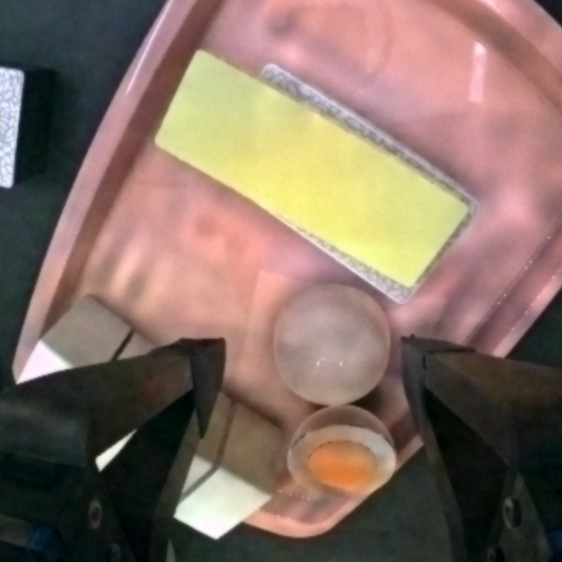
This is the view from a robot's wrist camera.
### In this picture, how far from the camera is the yellow block at pixel (340, 204) (centimetres)? Just the number.
11

### What is the depth value of the white egg at pixel (333, 345) (centimetres)? Just the number.
14

### Where along the depth axis is pixel (426, 63), counting from the camera (centimetres)? Just the number.
13

